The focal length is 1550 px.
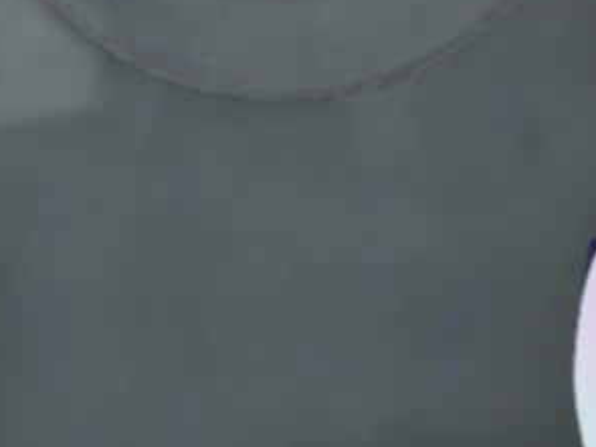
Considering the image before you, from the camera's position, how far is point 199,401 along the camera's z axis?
14.7 cm

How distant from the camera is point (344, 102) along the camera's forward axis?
0.148m

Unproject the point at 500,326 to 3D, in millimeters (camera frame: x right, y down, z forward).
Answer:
(19, 10, 149)

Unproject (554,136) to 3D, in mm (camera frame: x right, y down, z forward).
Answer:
(24, -8, 150)

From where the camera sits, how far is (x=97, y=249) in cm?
14.7

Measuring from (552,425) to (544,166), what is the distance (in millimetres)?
25

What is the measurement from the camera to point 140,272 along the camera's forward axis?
14.7 cm

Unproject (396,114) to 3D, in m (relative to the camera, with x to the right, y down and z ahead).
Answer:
(0.009, -0.010, 0.149)

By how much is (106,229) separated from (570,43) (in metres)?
0.048

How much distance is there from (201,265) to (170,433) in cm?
1.6

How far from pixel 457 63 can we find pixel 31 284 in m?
0.046

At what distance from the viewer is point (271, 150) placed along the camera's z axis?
0.148 meters

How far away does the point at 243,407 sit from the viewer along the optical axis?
14.8 centimetres

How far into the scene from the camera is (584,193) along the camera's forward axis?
0.150 m

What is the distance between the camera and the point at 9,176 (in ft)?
0.480

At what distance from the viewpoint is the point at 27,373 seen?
0.480 ft
